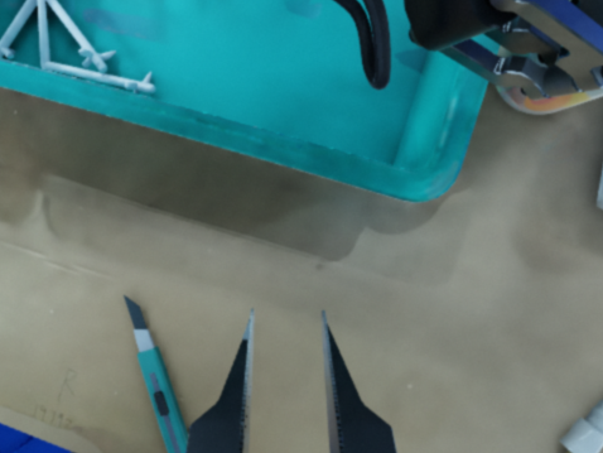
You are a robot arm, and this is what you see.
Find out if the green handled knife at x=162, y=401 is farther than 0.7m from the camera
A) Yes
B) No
B) No

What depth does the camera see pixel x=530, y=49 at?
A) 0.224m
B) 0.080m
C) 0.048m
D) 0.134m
D) 0.134m

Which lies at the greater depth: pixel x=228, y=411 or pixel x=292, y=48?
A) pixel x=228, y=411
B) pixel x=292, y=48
B) pixel x=292, y=48

